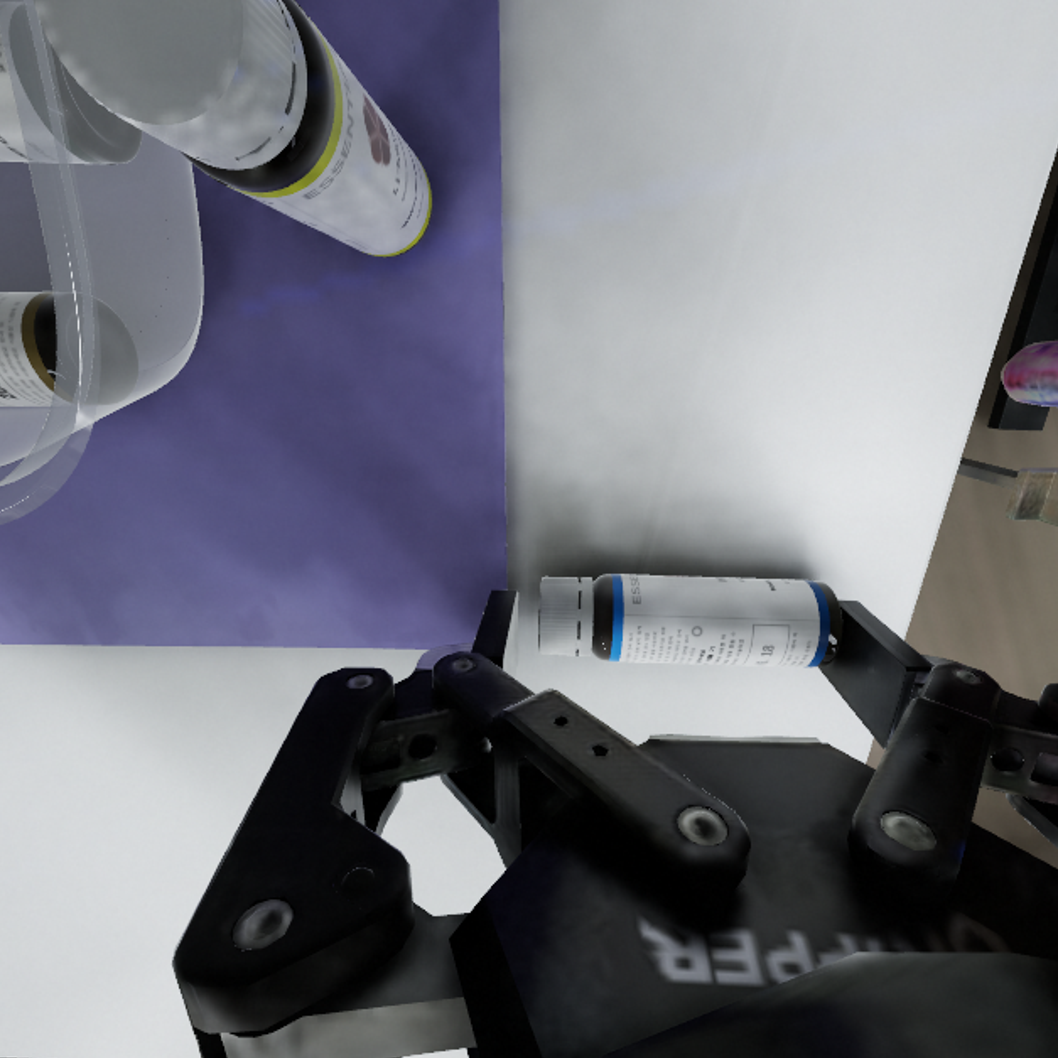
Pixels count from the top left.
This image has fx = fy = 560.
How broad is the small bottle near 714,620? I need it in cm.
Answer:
2.3
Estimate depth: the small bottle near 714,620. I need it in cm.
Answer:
14.2
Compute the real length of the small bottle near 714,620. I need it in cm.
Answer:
6.3
